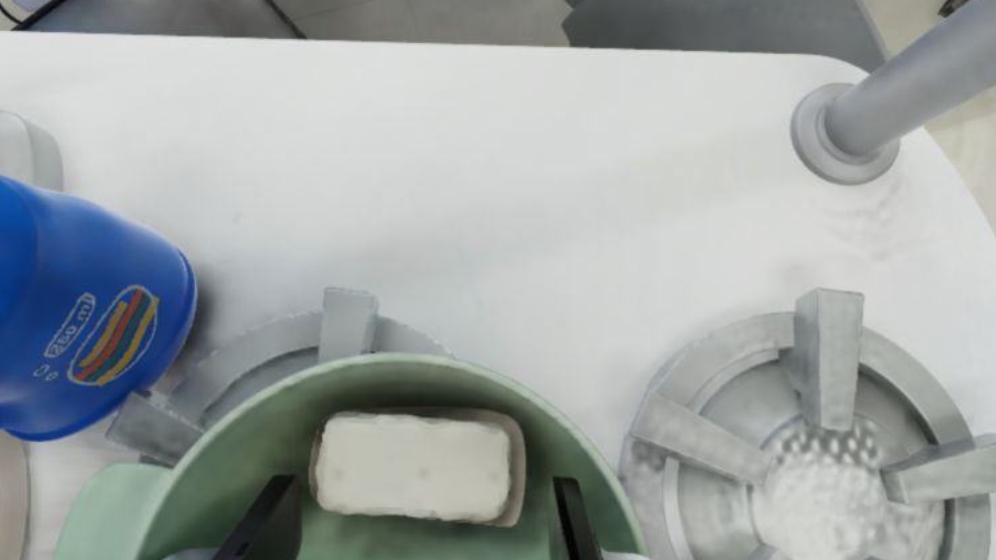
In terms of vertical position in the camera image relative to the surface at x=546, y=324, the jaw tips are further down.
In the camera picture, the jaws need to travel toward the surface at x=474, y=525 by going down.
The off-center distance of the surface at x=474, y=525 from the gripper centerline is 12 mm to the right.
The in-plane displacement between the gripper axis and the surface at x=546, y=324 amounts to 40 mm to the right and 30 mm up.
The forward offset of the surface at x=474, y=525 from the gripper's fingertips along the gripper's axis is 15 mm.
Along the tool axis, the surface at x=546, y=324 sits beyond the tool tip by 73 mm.
